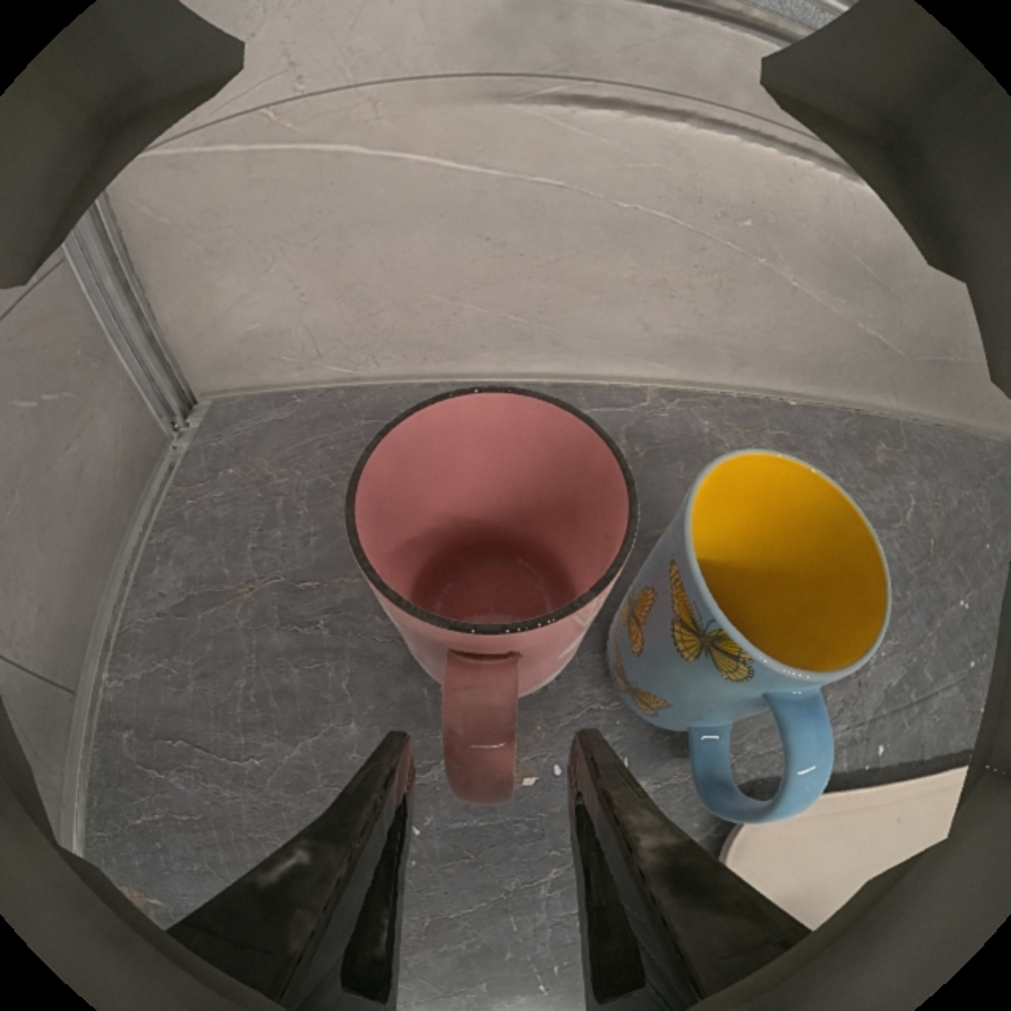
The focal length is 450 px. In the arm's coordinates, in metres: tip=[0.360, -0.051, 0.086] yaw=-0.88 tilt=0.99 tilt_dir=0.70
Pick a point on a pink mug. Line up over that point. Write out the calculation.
Pink mug: at (451, 555)
Where the gripper would land: (489, 754)
Error right in the image ≈ -0.021 m
Error up in the image ≈ 0.103 m
Image right, in the arm's axes = (cos(yaw), sin(yaw)) = (cos(-0.88), sin(-0.88)) = (0.637, -0.771)
Image up, in the arm's axes = (-sin(yaw), cos(yaw)) = (0.771, 0.637)
Move = error right * image right + error up * image up = -0.021 * (0.637, -0.771) + 0.103 * (0.771, 0.637) = (0.066, 0.082) m
New position = tip + move = (0.360, -0.051) + (0.066, 0.082) = (0.426, 0.031) m
Length of the move = sqrt(0.066^2 + 0.082^2) = 0.105 m
Lined up already (within 0.02 m)? 0.105 >= 0.02, so no
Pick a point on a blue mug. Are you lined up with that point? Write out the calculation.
Blue mug: at (776, 537)
Where the gripper would land: (489, 754)
Error right in the image ≈ 0.127 m
Error up in the image ≈ 0.082 m
Image right, in the arm's axes = (cos(yaw), sin(yaw)) = (cos(-0.88), sin(-0.88)) = (0.637, -0.771)
Image up, in the arm's axes = (-sin(yaw), cos(yaw)) = (0.771, 0.637)
Move = error right * image right + error up * image up = 0.127 * (0.637, -0.771) + 0.082 * (0.771, 0.637) = (0.144, -0.046) m
New position = tip + move = (0.360, -0.051) + (0.144, -0.046) = (0.504, -0.097) m
Length of the move = sqrt(0.144^2 + (-0.046)^2) = 0.151 m
Lined up (within 0.02 m)? 0.151 >= 0.02, so no
